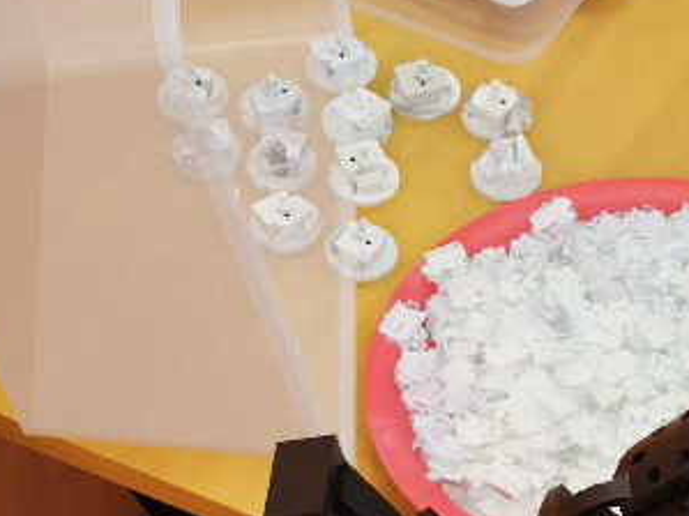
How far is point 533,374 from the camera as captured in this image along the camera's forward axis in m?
2.91

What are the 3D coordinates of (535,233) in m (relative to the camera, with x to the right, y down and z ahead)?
(0.085, -0.011, 2.980)

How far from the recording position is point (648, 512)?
91.47 inches

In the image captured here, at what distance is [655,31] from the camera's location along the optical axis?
10.145ft

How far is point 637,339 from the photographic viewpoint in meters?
2.92

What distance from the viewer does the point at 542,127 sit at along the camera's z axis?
3.05 meters

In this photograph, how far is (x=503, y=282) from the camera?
9.663ft

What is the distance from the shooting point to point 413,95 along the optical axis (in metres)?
3.05

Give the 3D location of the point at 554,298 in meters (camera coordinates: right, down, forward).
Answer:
(0.092, 0.018, 2.937)

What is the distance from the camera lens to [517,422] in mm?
2893

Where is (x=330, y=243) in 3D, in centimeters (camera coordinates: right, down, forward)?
(-0.6, -0.7, 299.2)

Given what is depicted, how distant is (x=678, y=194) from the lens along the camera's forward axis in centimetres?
299.2
